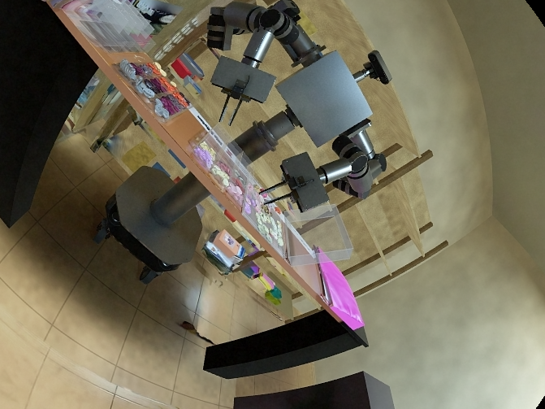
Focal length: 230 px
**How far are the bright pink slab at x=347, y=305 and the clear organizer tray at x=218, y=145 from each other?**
The real-world distance between the bright pink slab at x=347, y=305 and the clear organizer tray at x=218, y=145 is approximately 714mm.

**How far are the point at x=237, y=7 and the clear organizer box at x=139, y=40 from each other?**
The real-world distance between the point at x=237, y=7 and the clear organizer box at x=139, y=40 is approximately 282mm.

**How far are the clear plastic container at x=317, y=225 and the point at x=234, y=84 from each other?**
The real-world distance between the clear plastic container at x=317, y=225 and the point at x=234, y=84 is approximately 528mm.

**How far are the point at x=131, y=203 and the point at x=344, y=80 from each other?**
The real-world distance between the point at x=131, y=203 and the point at x=344, y=80 is approximately 1150mm.

